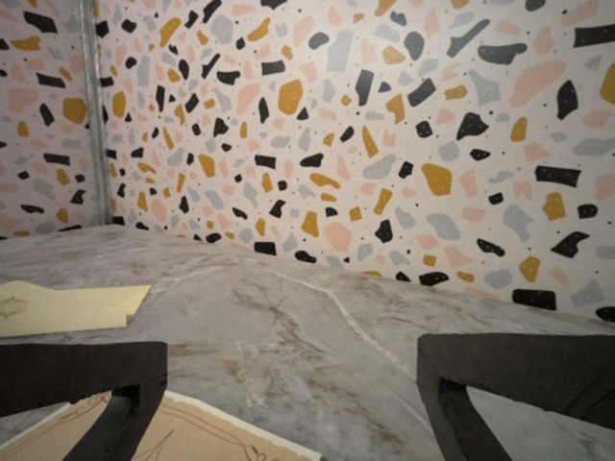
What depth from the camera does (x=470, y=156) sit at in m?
0.449

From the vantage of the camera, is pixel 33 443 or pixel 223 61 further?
pixel 223 61

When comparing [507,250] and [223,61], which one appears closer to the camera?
[507,250]

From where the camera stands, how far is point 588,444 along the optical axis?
19.8 centimetres

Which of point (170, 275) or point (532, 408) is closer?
point (532, 408)

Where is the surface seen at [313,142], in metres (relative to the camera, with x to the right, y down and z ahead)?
(0.012, -0.174, 0.551)

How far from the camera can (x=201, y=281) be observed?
0.434 metres

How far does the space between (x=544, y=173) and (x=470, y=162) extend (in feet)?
0.326

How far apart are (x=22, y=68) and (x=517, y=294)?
1.107 meters

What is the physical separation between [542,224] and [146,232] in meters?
0.822

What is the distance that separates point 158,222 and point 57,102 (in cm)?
37.3

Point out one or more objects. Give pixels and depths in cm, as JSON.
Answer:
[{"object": "yellow envelope", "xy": [55, 312], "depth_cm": 29.5}]

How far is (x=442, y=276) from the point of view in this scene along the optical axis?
493mm

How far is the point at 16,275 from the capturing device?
41.8 centimetres

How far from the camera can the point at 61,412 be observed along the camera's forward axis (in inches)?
7.75

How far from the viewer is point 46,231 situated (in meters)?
0.705

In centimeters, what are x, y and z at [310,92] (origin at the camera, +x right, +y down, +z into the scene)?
(0.7, -26.7, 53.8)

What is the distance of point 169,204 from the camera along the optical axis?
0.727 meters
